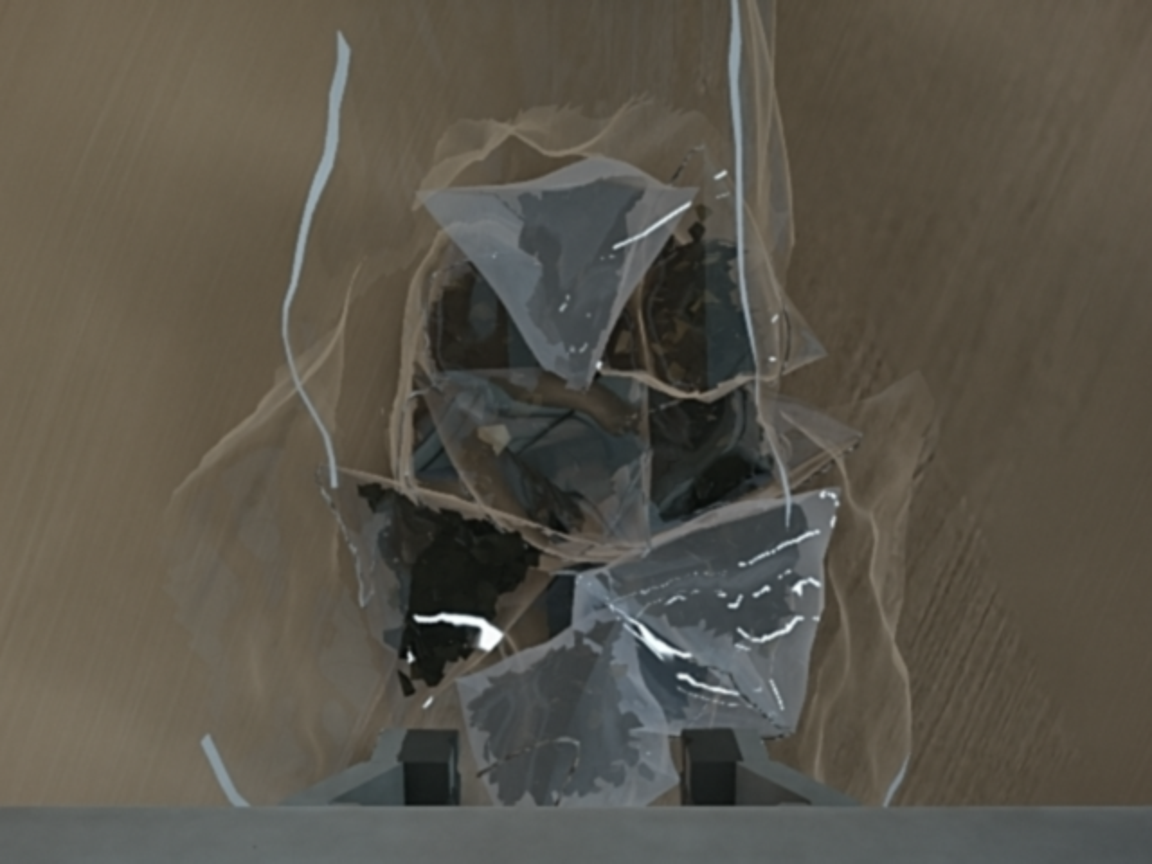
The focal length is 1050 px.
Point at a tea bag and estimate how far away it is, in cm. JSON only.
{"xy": [575, 751], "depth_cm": 19.4}
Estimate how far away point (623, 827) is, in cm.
14.5
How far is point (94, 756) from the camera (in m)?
0.252
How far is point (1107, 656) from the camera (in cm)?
24.9
